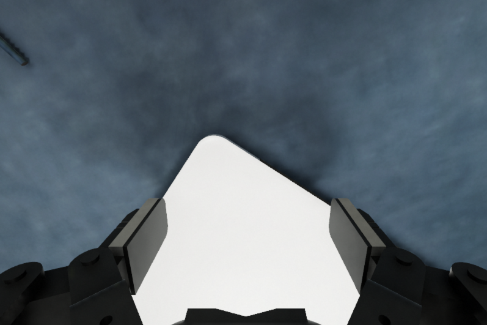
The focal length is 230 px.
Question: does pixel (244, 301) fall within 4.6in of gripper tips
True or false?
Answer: true

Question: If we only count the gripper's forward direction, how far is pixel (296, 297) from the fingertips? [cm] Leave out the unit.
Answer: 1.2

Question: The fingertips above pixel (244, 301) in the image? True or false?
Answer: true

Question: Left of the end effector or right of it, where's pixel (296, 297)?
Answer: right

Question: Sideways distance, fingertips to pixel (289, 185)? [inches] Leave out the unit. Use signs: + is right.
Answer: 0.9

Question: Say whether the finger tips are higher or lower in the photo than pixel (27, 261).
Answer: higher

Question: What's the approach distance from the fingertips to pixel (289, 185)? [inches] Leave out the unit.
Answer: 0.3

